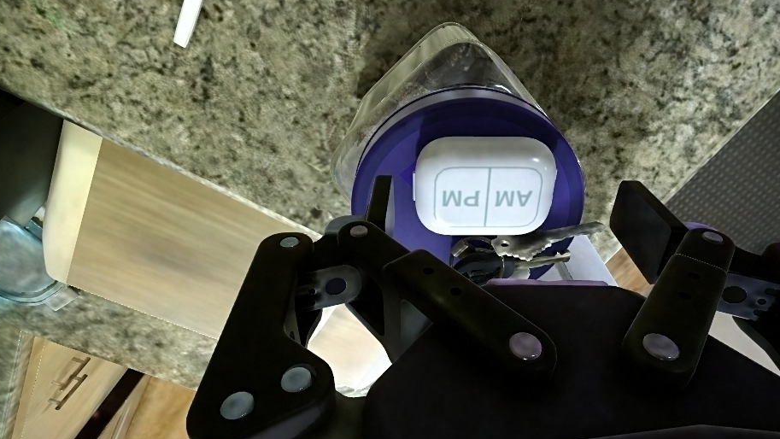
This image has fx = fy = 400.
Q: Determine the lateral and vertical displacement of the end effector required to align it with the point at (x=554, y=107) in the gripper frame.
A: 0.079 meters to the right, 0.021 meters down
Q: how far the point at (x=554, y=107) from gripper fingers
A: 0.207 meters
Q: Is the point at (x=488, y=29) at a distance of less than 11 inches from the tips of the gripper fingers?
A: yep
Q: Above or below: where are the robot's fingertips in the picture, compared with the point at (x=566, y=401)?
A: above
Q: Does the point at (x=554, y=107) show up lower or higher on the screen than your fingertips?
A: higher
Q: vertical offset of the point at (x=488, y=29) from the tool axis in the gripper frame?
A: 0.041 meters up
